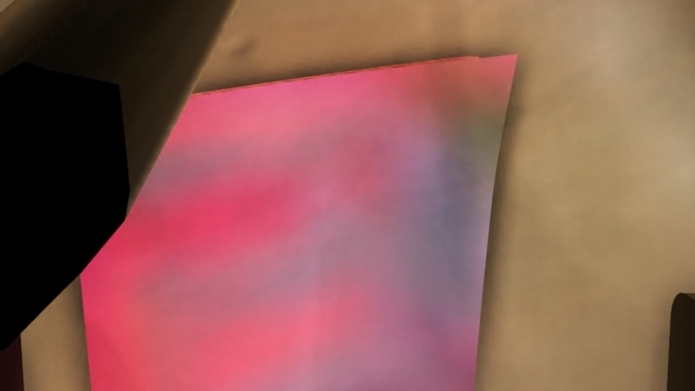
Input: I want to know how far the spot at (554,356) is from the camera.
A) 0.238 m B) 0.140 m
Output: B) 0.140 m
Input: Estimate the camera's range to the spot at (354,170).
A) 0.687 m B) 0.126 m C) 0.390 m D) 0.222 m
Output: B) 0.126 m
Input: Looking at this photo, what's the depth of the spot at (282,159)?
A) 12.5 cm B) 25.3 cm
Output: A) 12.5 cm
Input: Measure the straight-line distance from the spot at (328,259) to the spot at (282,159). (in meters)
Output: 0.017 m
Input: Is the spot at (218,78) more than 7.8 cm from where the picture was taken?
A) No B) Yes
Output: B) Yes
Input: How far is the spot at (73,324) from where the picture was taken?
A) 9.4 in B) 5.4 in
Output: B) 5.4 in
